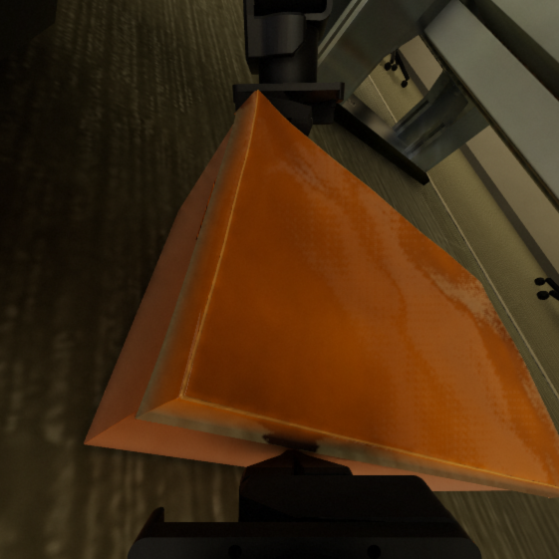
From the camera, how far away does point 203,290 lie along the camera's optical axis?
0.12 m

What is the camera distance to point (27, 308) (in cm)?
21.6

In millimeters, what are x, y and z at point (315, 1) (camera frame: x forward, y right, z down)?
(250, 31, -236)

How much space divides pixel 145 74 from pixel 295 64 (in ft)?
0.98

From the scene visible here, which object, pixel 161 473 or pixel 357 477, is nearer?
pixel 357 477

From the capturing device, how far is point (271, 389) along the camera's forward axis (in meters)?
0.12

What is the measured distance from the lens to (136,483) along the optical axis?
207 millimetres

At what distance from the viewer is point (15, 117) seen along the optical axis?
0.28 m

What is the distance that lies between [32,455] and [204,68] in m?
0.64

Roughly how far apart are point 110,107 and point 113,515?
0.41 m

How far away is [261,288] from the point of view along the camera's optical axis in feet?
0.47

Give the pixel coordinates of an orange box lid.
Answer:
(300, 262)

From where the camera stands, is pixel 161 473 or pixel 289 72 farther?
pixel 289 72

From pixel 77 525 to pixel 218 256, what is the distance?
19.4 centimetres

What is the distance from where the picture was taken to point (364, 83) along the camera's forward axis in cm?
162.8

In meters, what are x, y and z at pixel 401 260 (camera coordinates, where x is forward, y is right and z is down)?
(0.270, 0.112, -0.017)

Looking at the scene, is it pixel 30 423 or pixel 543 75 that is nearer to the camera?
pixel 30 423

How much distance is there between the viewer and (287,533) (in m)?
0.09
